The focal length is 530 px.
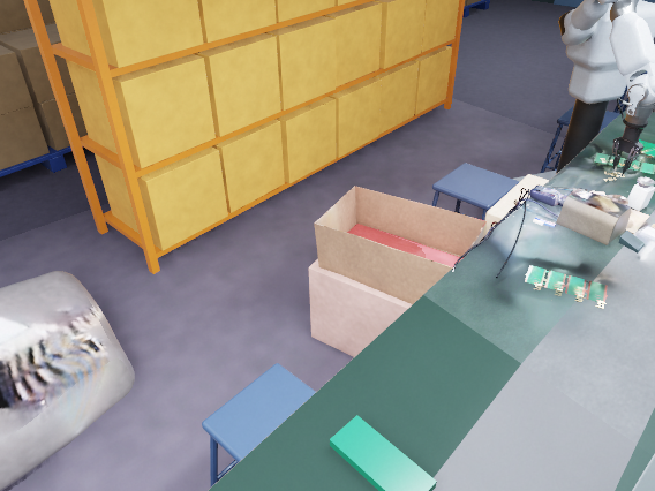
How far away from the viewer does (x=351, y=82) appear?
3224 mm

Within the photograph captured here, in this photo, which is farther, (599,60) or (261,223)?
(261,223)

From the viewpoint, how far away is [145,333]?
2.32 metres

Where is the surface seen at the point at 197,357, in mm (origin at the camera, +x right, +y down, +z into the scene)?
(-541, 468, 2212)

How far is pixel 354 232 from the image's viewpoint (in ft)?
7.33

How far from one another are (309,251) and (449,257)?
0.89 metres

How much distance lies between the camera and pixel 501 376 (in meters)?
1.20

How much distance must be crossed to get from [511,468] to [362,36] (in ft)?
8.84

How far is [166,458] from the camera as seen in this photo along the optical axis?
1850mm

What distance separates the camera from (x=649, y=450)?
1.05 metres

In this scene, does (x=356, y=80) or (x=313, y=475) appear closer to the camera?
(x=313, y=475)

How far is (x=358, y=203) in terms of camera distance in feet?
7.32

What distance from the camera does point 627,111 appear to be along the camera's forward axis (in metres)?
1.71

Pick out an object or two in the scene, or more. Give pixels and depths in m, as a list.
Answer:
- white bottle (635,197): 1.707 m
- green circuit board panel (600,293): 1.410 m
- brown box (582,206): 1.585 m

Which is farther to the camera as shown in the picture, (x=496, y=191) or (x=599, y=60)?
(x=496, y=191)

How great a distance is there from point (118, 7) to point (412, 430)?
6.029 ft

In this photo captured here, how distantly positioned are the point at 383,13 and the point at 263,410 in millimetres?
2598

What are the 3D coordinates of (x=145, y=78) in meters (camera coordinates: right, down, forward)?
(-0.765, -0.702, 2.202)
